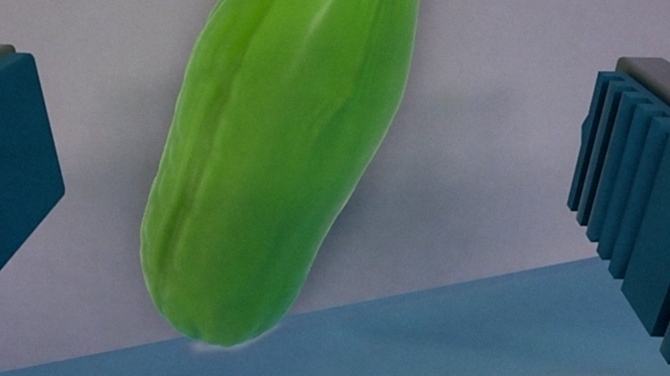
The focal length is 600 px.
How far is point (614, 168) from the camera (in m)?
0.07
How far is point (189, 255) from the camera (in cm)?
14.3
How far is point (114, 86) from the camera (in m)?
0.17
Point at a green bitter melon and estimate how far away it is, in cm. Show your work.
Position in the image: (252, 145)
Endpoints: (196, 41), (384, 135)
Span in pixels = √((384 - 196)² + (135 - 41)²) = 210 px
True span ≈ 4.7 cm
Depth = focal length × true span / span in pixels = 600 × 4.7 / 210 = 13.4 cm
